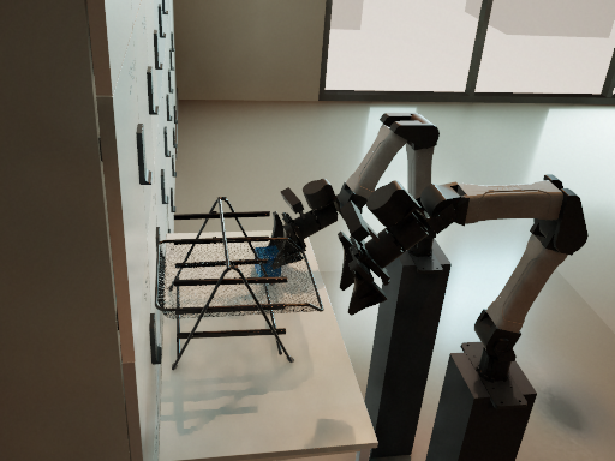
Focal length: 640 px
Q1. What is the depth value of the black mesh rack at pixel (275, 280) in m? A rough figure will do. Answer in JSON.
A1. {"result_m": 1.3}

Q2. how far away is pixel (284, 455) from the camera in this shot
Measure in m. A rough figure will do. Answer in JSON.
A2. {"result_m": 1.2}

Q3. Can you tell me whether the white locker door at pixel (114, 112) or pixel (577, 377) is closer to the camera? Answer in JSON.
A3. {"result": "white locker door at pixel (114, 112)"}

Q4. What's the spatial distance between the black mesh rack at pixel (275, 280) and the white locker door at pixel (114, 112) in m? A rough figure will do. Answer in JSON.
A4. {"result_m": 0.5}

Q5. Is pixel (424, 172) more than 2.4 m from where the picture was taken? Answer in JSON.
A5. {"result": false}

